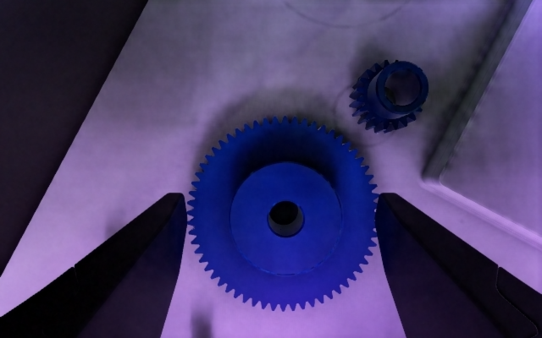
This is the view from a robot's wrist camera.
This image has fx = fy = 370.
Query: Depth estimate for the surface at [500, 73], please. (in cm) Leave out the unit.
Result: 11.4
Query: For this image, determine the depth of the surface at [427, 173]. (in cm) Leave out the unit.
Result: 12.3
Query: Give the depth of the surface at [146, 8] relative to the camera. (in cm) Leave out the unit.
Result: 12.7
Query: the depth at the surface at [369, 150]? (in cm) Leave out the unit.
Result: 12.7
